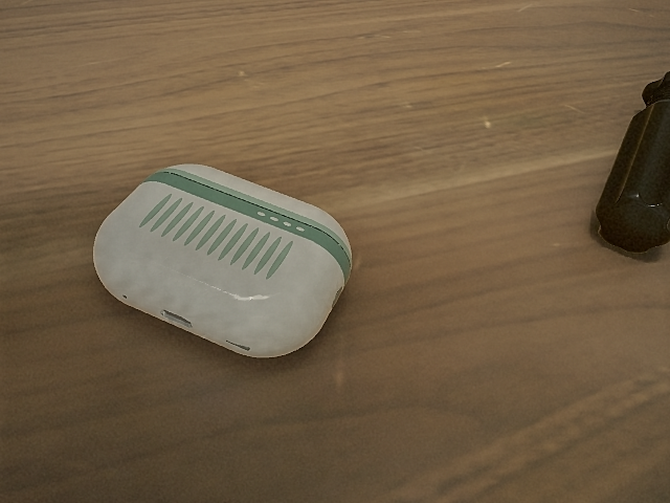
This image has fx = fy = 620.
### camera to the white case located at [237, 290] distance pls
Answer in centimetres. No need to be exact. Answer in JSON.
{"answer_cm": 13}

### How far back from the lens is the point at [386, 202]? Answer in centimetres. No need to be exact. Answer in JSON.
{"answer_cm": 19}

### Can you tell how much farther the camera is from the point at [173, 133] than from the point at [515, 459]? Answer in centimetres. No need to be exact. Answer in JSON.
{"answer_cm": 6}

### How far off is the point at [123, 491] from whoever took this picture? Answer in centimetres. No need to be exact. Answer in JSON.
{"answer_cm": 12}

### Is distance camera to the point at [263, 351] smaller than 6.5 centimetres? Answer in JSON.
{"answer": false}

### depth of the point at [158, 473]
Answer in centimetres. No need to be exact. Answer in JSON.
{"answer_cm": 13}

### What is the depth value of the point at [235, 491]? Answer in centimetres. No need to be exact. Answer in JSON.
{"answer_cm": 13}

